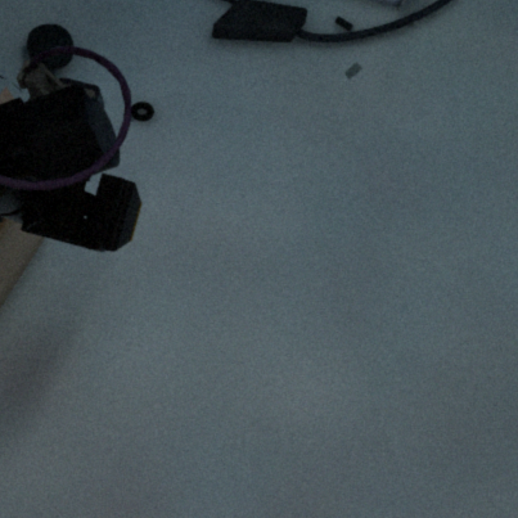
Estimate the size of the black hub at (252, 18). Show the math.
Physical size ≈ 9.6 cm
Endpoints: (219, 17), (305, 22)
Size in the image = √((305 − 219)² + (22 − 17)²) = 86 px
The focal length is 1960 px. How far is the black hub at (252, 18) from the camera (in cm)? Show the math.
Depth = focal length × physical size / size in the image = 1960 × 9.6 / 86 = 218.8 cm
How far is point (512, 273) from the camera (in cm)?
193.6
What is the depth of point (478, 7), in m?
2.180
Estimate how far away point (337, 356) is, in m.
1.858
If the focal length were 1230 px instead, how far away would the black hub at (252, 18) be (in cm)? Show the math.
Depth = focal length × physical size / size in the image = 1230 × 9.6 / 86 = 137.3 cm
